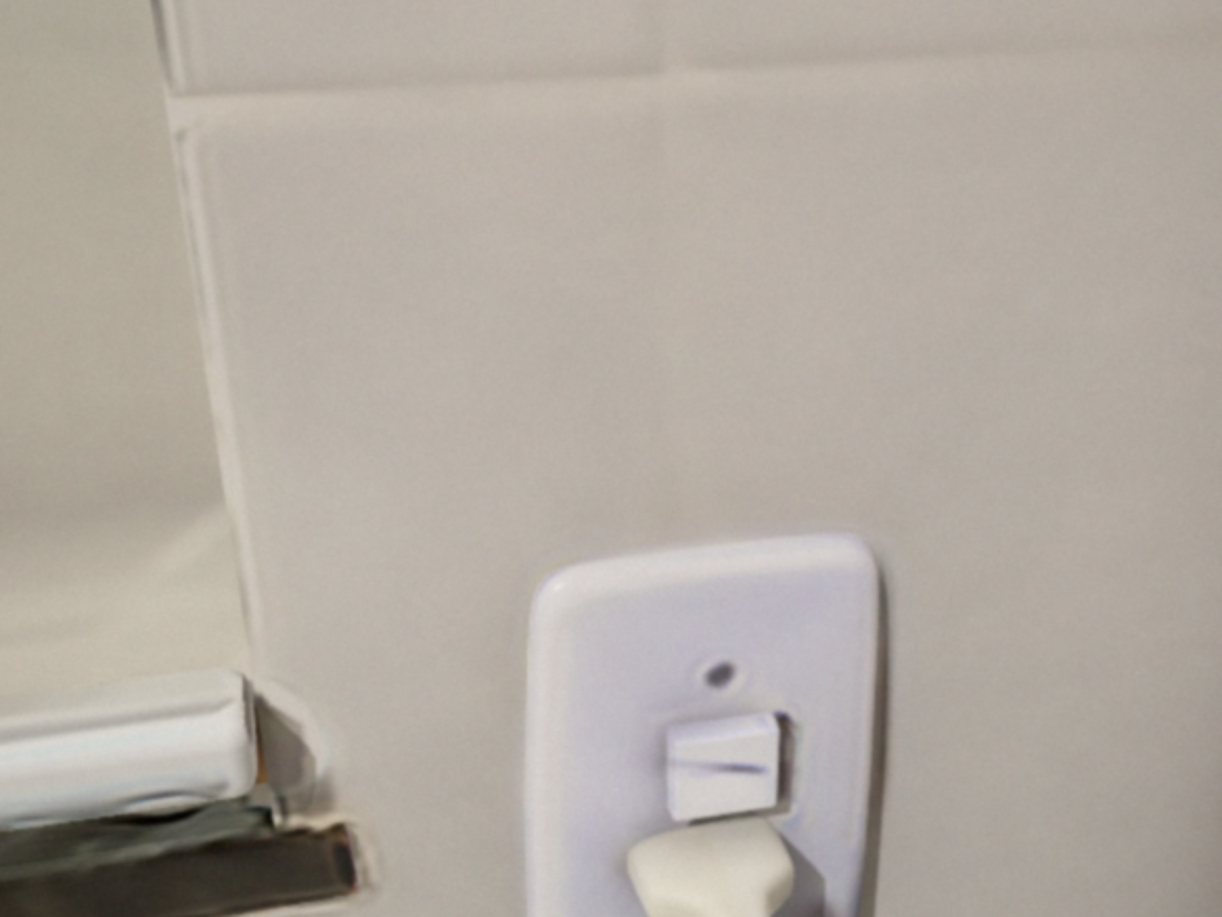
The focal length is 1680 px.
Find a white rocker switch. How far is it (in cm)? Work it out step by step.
Pixel: (714, 767)
Opposite edges: (667, 774), (777, 759)
Size in pixels = sqrt((777 - 667)**2 + (774 - 759)**2) = 111 px
Actual size ~ 2.5 cm
Depth = focal length * actual size / size in pixels = 1680 * 2.5 / 111 = 37.8 cm
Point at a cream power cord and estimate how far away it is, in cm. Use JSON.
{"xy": [712, 865], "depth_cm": 36.9}
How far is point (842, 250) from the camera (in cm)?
33.5
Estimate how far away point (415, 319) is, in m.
0.32
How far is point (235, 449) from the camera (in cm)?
31.8
